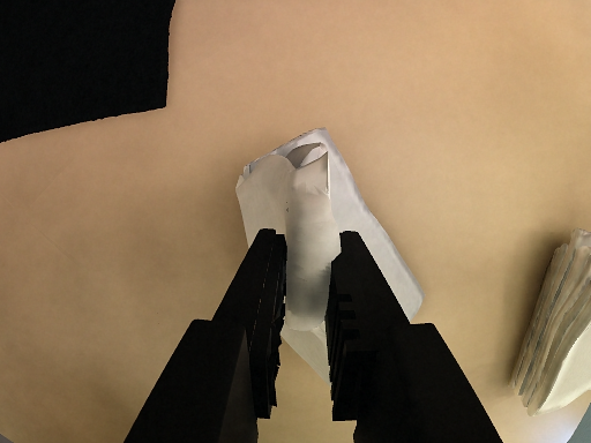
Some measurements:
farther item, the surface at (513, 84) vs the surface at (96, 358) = surface at (96, 358)
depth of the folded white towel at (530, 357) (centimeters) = 19.3
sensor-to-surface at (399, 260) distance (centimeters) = 19.6
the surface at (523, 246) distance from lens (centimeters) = 20.6
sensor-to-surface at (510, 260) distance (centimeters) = 20.8
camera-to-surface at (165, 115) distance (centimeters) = 19.3
